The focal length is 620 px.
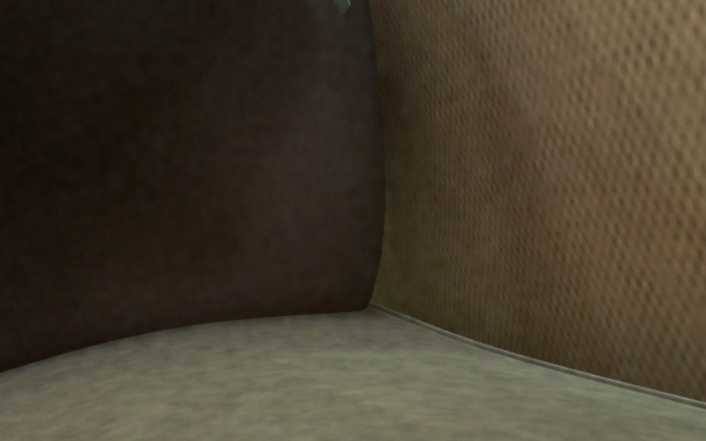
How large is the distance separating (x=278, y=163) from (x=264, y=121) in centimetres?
1.1

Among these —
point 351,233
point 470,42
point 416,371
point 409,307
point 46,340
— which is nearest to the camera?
point 416,371

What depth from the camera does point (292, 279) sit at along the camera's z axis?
157 mm

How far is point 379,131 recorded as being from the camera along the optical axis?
178mm

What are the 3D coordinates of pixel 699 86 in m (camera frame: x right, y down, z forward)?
(0.073, -0.028, 0.136)

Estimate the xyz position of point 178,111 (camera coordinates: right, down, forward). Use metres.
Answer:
(-0.042, -0.026, 0.146)

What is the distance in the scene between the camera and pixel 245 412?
0.075 meters

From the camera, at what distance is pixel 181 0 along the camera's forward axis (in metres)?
0.149

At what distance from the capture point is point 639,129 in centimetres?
15.4

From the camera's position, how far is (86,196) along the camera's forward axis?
0.139 metres

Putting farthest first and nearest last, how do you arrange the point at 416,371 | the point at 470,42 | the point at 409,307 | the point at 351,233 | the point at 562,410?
the point at 409,307 > the point at 470,42 > the point at 351,233 > the point at 416,371 > the point at 562,410

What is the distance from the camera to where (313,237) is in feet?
0.516

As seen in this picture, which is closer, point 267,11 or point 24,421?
point 24,421

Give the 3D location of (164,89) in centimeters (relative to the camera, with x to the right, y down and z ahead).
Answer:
(-4.5, -3.2, 14.6)

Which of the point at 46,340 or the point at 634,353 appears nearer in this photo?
the point at 46,340

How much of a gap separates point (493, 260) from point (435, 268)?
47mm

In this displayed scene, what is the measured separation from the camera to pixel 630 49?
149 mm

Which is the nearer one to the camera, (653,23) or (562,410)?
(562,410)

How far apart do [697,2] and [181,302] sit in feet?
0.429

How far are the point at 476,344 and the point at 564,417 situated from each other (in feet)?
0.254

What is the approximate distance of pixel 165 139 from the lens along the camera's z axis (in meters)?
0.145

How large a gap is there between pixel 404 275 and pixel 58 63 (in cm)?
20.2

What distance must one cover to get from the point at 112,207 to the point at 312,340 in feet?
0.191
